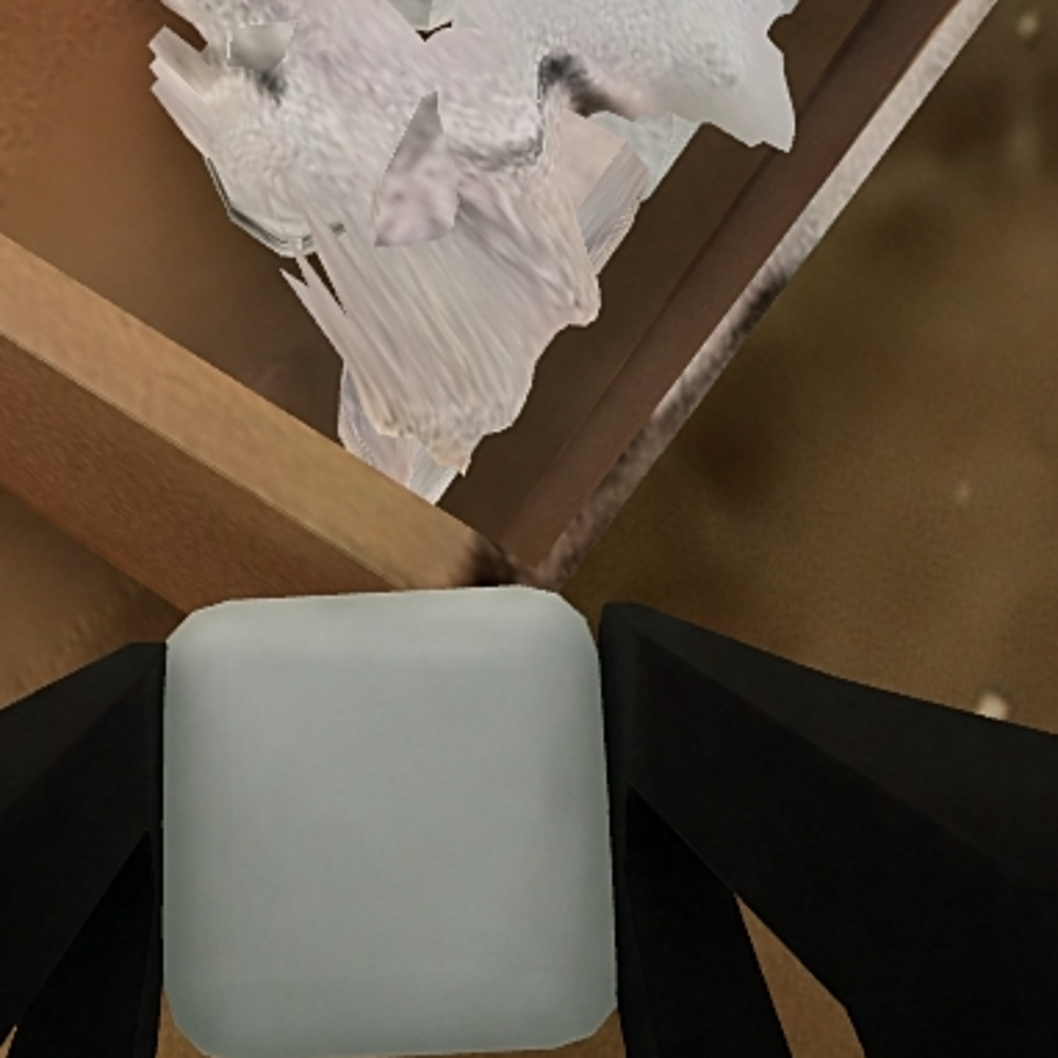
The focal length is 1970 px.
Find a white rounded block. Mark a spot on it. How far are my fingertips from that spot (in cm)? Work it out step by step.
Where the fingertips would meet: at (383, 707), depth ≈ 13.6 cm
White rounded block: at (461, 843), depth ≈ 12.5 cm
Forward = object depth - fingertip depth = 12.5 - 13.6 = -1.1 cm
Right of the fingertips ≈ 0.5 cm
Down from the fingertips ≈ 0.7 cm
Straight-line distance = √(forward² + right² + down²) = √((-1.1)² + 0.5² + 0.7²) = 1.4 cm
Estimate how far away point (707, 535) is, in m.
0.241
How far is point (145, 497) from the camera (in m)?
0.202
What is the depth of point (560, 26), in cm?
21.4
